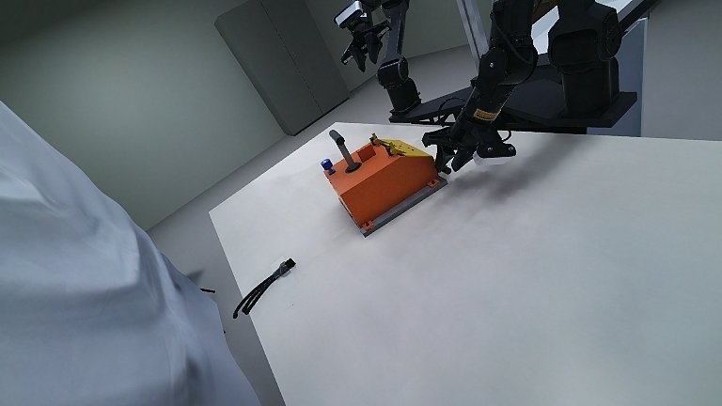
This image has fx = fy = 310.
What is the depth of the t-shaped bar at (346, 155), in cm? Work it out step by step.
Real size ≈ 9.7 cm
Edges: (334, 129), (354, 170)
Size in the image = √((354 - 334)² + (170 - 129)²) = 46 px
Distance = focal length · real size / size in the image = 310 · 9.7 / 46 = 65.4 cm
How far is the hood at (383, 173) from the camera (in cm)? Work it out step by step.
Real size ≈ 17.0 cm
Edges: (342, 201), (411, 156)
Size in the image = √((411 - 342)² + (201 - 156)²) = 82 px
Distance = focal length · real size / size in the image = 310 · 17.0 / 82 = 64.3 cm
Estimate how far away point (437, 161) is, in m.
0.633
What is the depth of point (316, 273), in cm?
63.7
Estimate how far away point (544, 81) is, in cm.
78.2
